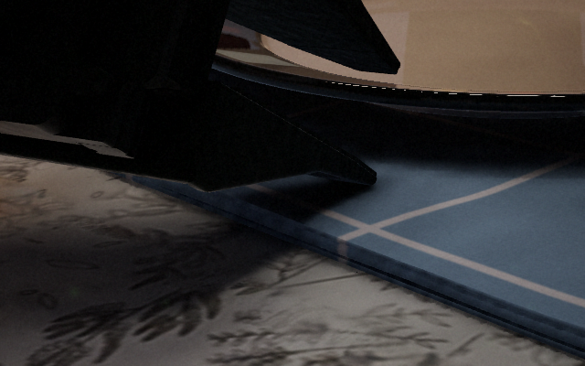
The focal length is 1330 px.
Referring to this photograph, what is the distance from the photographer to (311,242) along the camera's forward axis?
302 millimetres

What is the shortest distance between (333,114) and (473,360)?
0.484 feet

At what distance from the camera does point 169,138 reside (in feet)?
0.850

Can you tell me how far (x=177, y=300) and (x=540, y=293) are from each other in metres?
0.075

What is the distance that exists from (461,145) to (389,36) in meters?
0.102

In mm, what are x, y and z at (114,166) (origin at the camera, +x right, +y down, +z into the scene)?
(-35, -3, 264)

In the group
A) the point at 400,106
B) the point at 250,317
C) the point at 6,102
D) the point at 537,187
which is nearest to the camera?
the point at 6,102

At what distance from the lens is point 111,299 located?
0.280 metres

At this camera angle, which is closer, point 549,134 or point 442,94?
point 442,94

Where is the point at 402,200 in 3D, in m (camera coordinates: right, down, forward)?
(0.026, 0.004, 0.315)

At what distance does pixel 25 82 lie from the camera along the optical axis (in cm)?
24.8

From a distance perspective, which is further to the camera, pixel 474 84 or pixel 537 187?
pixel 474 84

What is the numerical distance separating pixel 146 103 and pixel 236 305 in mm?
50

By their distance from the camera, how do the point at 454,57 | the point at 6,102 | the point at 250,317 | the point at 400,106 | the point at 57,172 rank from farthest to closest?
1. the point at 454,57
2. the point at 400,106
3. the point at 57,172
4. the point at 250,317
5. the point at 6,102

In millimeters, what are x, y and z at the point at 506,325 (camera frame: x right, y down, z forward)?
(43, 28, 263)

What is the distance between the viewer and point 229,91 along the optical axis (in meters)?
0.262

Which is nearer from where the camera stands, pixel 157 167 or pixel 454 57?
pixel 157 167

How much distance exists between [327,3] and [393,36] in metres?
0.156

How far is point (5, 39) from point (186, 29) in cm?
3.5

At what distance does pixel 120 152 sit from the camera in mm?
248

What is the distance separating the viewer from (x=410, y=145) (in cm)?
35.8

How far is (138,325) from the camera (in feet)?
0.881

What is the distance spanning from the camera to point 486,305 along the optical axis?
0.873ft
